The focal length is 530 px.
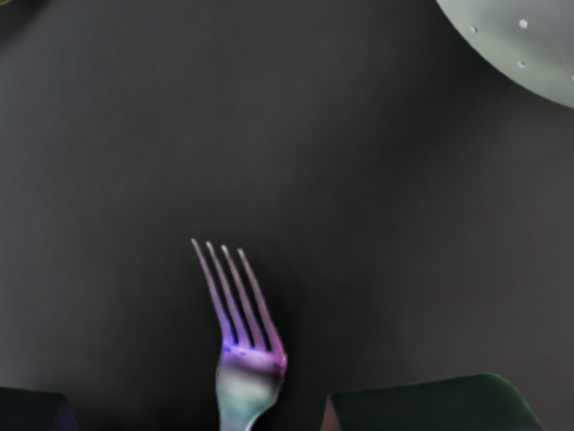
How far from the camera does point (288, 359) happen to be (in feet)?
0.518

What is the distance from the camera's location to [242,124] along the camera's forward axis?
0.565ft

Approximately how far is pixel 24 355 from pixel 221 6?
18.9 cm

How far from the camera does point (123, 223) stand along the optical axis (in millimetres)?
200

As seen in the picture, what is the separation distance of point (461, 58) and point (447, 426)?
0.113 metres

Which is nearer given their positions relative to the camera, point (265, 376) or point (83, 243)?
point (265, 376)

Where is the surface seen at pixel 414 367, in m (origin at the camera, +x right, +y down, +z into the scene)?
(0.035, 0.041, 0.137)

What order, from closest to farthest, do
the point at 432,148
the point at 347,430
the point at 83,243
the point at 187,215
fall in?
the point at 347,430 < the point at 432,148 < the point at 187,215 < the point at 83,243

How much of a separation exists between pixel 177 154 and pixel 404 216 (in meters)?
0.087

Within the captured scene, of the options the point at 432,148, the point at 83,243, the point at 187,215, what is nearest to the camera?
the point at 432,148

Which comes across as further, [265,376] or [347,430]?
[265,376]

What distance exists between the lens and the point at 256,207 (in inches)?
6.59

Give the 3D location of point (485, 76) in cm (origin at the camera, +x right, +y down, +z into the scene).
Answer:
(5.4, -3.5, 13.1)

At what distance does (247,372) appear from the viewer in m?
0.162

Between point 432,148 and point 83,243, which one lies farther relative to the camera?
point 83,243

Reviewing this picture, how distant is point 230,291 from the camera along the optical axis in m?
0.159

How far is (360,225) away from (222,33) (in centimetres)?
8.6

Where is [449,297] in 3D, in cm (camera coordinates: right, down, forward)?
(4.3, 2.2, 13.4)

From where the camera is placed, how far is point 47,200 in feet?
0.754

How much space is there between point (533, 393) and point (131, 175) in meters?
0.158

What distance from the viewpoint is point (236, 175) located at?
0.172 meters

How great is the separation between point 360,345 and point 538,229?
5.7 cm

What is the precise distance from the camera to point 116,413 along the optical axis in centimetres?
19.6
